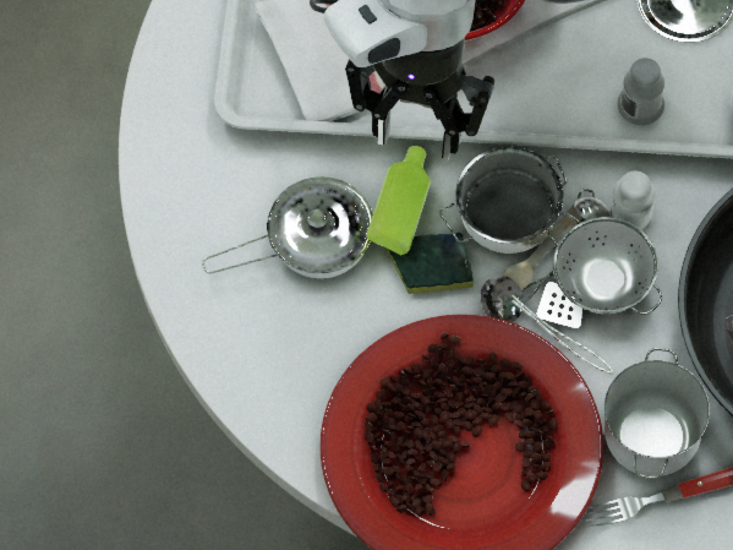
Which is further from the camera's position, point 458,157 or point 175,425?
point 175,425

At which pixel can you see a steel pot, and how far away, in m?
(502, 213), 2.849 m

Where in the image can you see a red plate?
[479,504]

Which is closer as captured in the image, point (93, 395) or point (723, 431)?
point (723, 431)

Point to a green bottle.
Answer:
[390, 229]

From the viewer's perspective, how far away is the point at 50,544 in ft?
11.45

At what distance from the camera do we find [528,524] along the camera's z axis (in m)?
2.71

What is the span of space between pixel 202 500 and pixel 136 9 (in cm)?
66.5

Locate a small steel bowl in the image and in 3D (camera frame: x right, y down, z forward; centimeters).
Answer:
[601, 275], at (22.1, 0.0, 281.4)

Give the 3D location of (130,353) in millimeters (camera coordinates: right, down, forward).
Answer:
(-283, 94, 3587)

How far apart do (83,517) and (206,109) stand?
766 mm

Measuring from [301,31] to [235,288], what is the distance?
272mm

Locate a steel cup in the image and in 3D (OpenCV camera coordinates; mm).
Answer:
(643, 434), at (254, 146, 2756)

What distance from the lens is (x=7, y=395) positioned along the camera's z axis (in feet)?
11.71

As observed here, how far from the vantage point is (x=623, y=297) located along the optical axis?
280.1 cm

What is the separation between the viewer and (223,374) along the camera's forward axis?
9.151ft

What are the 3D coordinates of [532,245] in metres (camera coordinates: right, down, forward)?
(0.157, -0.028, 2.825)

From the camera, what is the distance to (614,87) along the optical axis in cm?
289.9

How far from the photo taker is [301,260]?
2.80 m

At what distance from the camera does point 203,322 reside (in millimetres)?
2811

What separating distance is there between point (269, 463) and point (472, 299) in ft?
0.82
